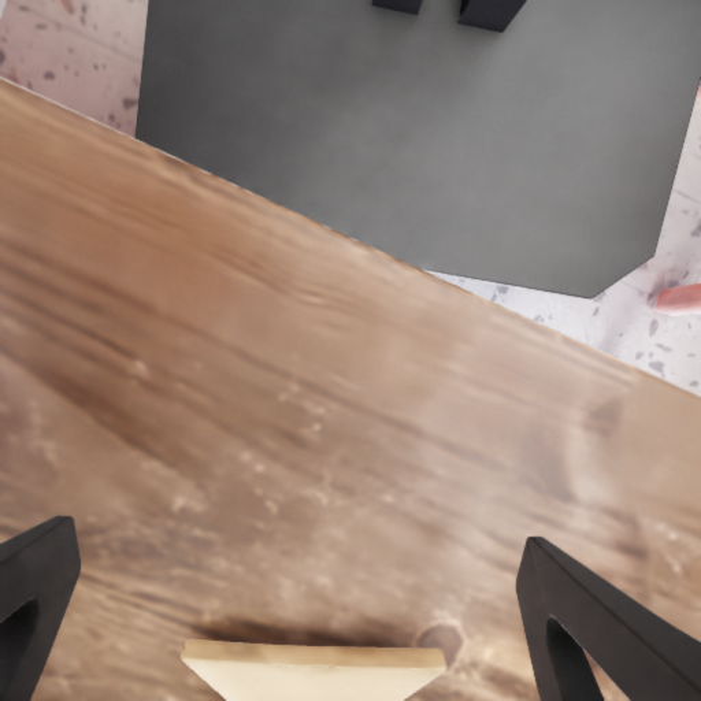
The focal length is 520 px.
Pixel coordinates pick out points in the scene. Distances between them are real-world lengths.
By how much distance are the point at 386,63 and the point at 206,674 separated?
587 millimetres

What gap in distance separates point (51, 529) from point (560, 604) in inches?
3.55

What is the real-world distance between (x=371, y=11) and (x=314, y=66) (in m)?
0.08

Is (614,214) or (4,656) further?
(614,214)

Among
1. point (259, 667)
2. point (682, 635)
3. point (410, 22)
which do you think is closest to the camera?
point (682, 635)

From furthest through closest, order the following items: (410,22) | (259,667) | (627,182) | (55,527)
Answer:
1. (627,182)
2. (410,22)
3. (259,667)
4. (55,527)

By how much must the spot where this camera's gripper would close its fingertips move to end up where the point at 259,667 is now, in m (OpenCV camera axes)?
(-0.013, 0.038, 0.023)

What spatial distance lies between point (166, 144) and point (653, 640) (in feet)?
2.01

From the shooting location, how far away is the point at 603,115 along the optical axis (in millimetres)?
579

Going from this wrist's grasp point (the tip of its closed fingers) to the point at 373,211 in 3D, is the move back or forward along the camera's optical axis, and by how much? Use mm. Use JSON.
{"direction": "forward", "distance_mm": 482}

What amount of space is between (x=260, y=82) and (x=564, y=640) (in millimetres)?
593

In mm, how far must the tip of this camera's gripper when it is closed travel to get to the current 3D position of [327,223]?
516

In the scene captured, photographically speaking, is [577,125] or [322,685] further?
[577,125]

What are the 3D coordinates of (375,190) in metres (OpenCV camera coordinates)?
(0.028, -0.179, 0.583)

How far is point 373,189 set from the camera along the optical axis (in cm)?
58.3

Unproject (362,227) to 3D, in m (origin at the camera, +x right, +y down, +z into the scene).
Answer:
(0.013, -0.139, 0.590)

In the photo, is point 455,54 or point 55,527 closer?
point 55,527

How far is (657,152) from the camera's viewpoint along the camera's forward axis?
23.18 inches

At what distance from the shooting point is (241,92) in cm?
56.0

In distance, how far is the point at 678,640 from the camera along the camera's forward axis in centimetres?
6.9

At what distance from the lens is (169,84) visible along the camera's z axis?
556 mm

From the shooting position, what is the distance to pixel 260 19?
0.55 m

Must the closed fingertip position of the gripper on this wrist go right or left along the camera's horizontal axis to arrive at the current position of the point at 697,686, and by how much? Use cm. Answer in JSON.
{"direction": "right", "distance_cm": 4.9}

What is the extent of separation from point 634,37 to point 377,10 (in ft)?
0.93

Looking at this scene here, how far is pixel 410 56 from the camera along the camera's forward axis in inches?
22.09

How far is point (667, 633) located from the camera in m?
0.07

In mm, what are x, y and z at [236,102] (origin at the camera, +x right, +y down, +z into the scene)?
(-124, -269, 562)
